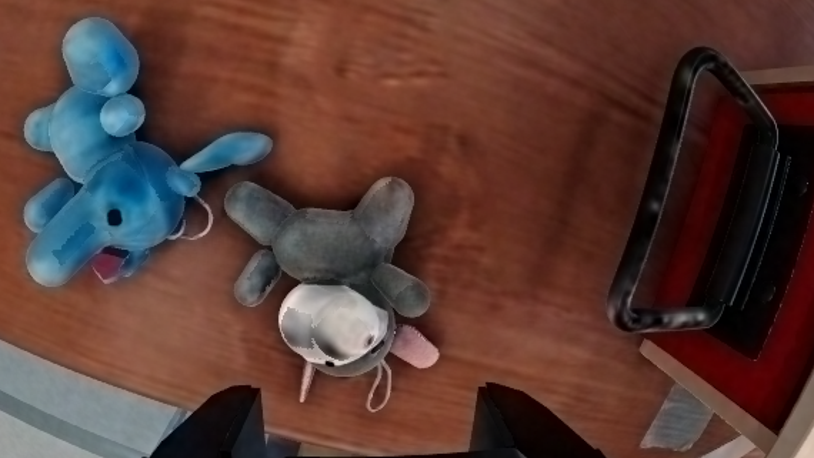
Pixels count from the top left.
- sideways offset of the drawer at (733, 250) from fingertips: Right: 13 cm.
- TCP centering move for the blue elephant plush toy at (116, 197): Left: 7 cm; up: 5 cm.
- point (477, 39) lateral position vs fingertips: Right: 4 cm.
- fingertips → point (223, 326): 8 cm.
- remaining stroke from the fingertips to the drawer at (733, 250): 2 cm.
